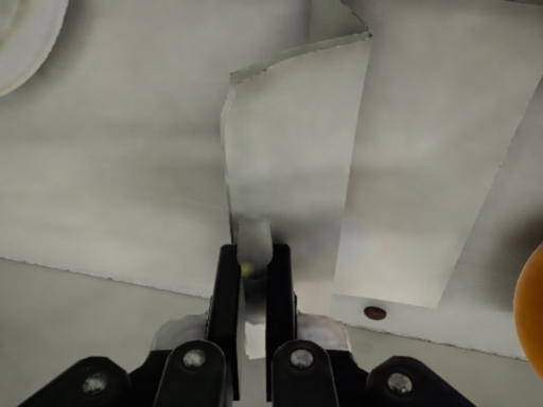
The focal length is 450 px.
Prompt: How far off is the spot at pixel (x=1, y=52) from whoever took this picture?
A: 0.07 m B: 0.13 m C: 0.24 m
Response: B: 0.13 m

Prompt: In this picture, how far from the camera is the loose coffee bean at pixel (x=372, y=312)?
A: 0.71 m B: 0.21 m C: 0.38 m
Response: B: 0.21 m

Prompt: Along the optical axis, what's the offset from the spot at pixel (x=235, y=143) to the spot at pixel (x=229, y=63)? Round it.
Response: 0.03 m

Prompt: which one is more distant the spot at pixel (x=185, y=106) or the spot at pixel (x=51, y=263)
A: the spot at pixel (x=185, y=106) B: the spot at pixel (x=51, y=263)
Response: B: the spot at pixel (x=51, y=263)

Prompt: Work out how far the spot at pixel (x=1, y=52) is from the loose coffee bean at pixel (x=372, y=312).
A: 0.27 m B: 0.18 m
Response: B: 0.18 m

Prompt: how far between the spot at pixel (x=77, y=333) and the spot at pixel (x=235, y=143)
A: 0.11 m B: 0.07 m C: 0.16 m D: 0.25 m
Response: C: 0.16 m

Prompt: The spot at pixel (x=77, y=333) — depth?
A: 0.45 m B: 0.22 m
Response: B: 0.22 m

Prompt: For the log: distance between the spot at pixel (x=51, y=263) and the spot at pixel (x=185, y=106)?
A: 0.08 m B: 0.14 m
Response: B: 0.14 m

